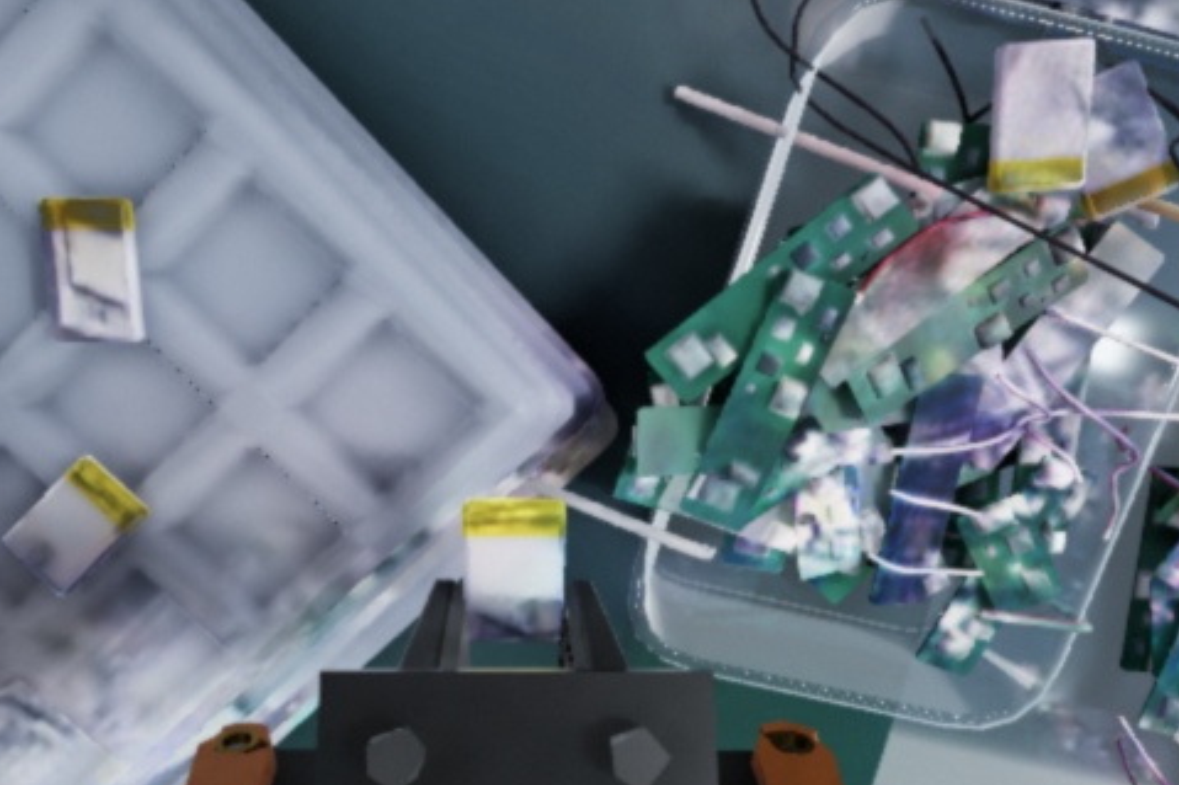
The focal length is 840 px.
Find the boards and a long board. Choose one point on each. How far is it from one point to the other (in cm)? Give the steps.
Boards: at (1010, 375), depth ≈ 21.7 cm
Long board: at (791, 340), depth ≈ 20.0 cm
Offset across the image ≈ 6.3 cm
Depth offset = 21.7 − 20.0 = 1.7 cm
Distance = √(offset across the image² + depth offset²) = √(6.3² + 1.7²) = 6.5 cm
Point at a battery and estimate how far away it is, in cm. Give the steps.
Position in the image: (493, 535)
Opposite edges: (462, 569), (563, 569)
Size in the image = 563 − 462 = 101 px
Real size ≈ 2.1 cm
Depth = focal length × real size / size in the image = 840 × 2.1 / 101 = 17.5 cm
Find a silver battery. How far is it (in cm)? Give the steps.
Position in the image: (107, 279)
Opposite edges: (83, 197), (97, 341)
Size in the image = √((97 − 83)² + (341 − 197)²) = 145 px
Real size ≈ 3.3 cm
Depth = focal length × real size / size in the image = 840 × 3.3 / 145 = 19.1 cm
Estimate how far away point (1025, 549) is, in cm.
22.2
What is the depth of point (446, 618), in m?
0.168
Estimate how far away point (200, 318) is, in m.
0.206
